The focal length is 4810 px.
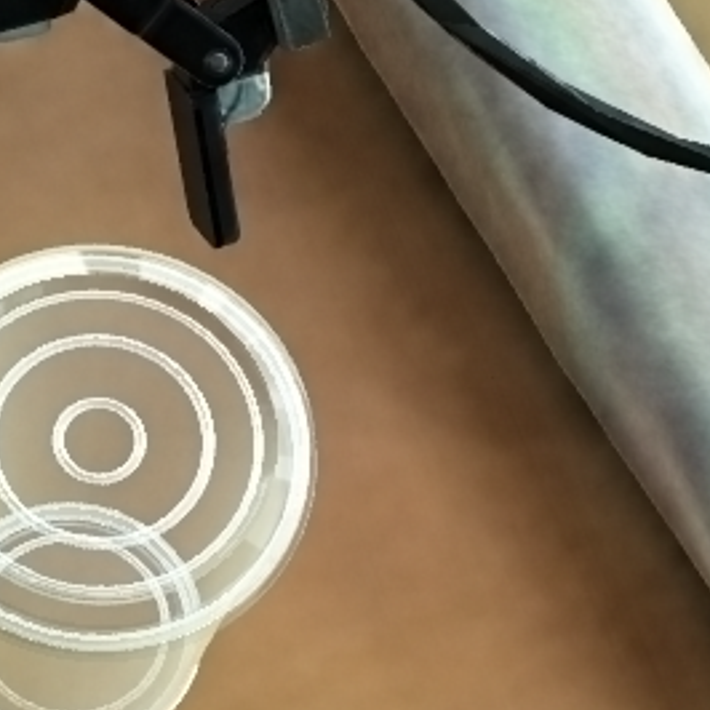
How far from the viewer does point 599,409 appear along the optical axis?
46.91 inches

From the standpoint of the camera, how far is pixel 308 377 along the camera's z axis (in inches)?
47.07

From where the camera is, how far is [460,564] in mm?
1180

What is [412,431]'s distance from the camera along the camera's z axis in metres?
1.193

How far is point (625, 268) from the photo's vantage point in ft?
3.825

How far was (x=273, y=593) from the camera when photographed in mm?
1172

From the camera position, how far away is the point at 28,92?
1.218 m
